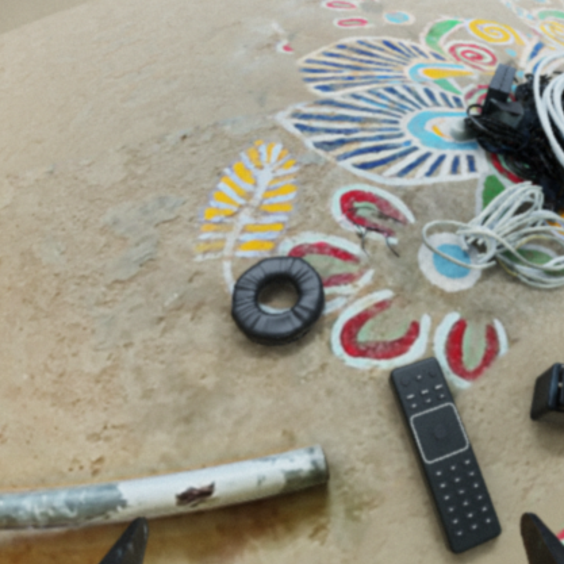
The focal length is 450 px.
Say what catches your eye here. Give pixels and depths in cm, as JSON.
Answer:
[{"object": "black adapter", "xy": [561, 387], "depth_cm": 29.6}, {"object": "long cylinder", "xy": [15, 505], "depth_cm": 28.6}, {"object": "black remote", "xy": [433, 403], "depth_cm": 33.0}]

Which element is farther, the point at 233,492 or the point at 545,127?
the point at 545,127

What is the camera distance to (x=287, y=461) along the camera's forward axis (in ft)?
1.01

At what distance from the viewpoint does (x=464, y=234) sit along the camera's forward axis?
0.41 metres

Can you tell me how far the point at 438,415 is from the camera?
0.32 m

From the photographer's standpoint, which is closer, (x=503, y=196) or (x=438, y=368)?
(x=438, y=368)

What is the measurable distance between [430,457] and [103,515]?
0.25 meters

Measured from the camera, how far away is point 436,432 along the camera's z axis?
0.32 m

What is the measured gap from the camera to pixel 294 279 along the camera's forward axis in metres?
0.40

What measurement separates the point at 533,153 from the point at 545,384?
28.8 centimetres

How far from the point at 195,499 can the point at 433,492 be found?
17.4 centimetres

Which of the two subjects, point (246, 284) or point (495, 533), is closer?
point (495, 533)

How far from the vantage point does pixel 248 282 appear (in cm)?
39.7

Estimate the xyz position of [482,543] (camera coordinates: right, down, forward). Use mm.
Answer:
(144, 197, 271)

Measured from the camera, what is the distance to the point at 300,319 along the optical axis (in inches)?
14.78

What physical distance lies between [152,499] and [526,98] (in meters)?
0.63

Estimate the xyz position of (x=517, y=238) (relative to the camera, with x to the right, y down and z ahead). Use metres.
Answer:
(0.239, -0.042, 0.411)

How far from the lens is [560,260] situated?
39.1 cm
